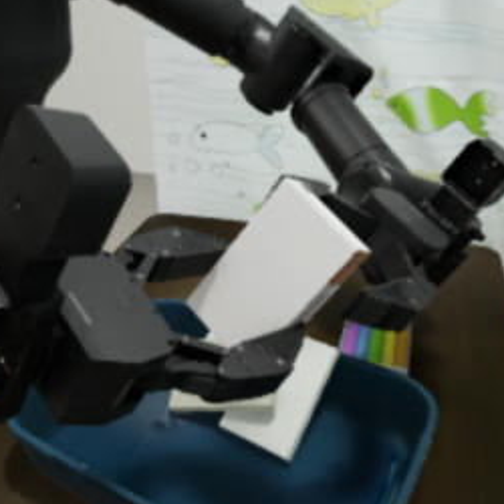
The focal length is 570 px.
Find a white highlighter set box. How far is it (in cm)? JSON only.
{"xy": [285, 281], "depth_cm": 39.0}
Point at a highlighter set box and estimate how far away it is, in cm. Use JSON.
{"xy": [277, 428], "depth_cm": 53.8}
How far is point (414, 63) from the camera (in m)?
0.831
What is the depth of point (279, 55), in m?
0.733
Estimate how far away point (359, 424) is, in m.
0.571
